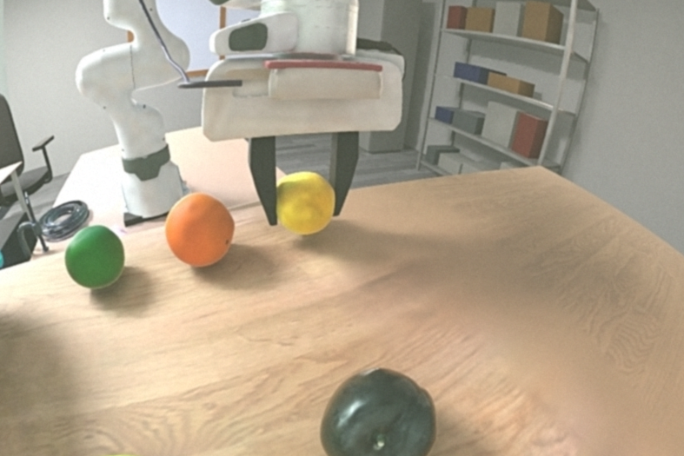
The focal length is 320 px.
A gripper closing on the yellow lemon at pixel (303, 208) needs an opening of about 0.059 m.
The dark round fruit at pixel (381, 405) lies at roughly 0.141 m from the camera.
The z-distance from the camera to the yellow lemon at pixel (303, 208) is 0.313 m.
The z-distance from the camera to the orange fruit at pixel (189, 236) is 0.265 m.
